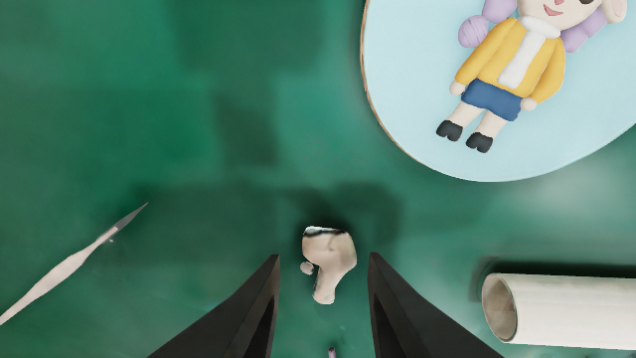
In camera coordinates, the spot at 12,282 has a depth of 0.146 meters.
Depth-wise, of the spot at 632,95 and the spot at 64,294, the nearer is the spot at 632,95.
Between the spot at 541,23 and the white rolling pipe located at 525,295, the lens is nearest to the spot at 541,23.
The spot at 318,328 sits 0.143 meters from the camera.
The spot at 503,177 appears at a camera distance of 0.100 meters.
